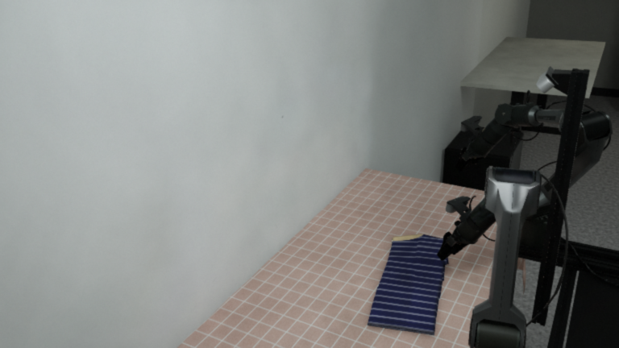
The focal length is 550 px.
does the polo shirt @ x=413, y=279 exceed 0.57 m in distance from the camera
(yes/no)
Yes.
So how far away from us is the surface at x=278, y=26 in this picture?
1.39 m.
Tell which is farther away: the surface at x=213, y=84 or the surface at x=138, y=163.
The surface at x=213, y=84.
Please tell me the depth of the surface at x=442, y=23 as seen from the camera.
2.71 m.
